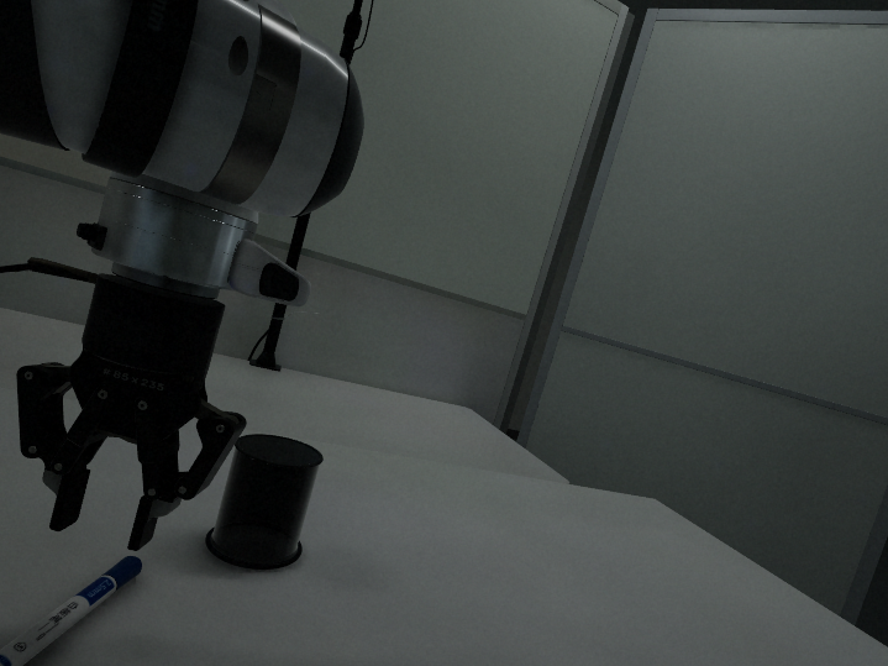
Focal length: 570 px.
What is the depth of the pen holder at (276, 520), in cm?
53.6
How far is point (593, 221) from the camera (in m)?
1.732
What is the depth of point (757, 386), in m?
1.505
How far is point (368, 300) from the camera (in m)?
1.584
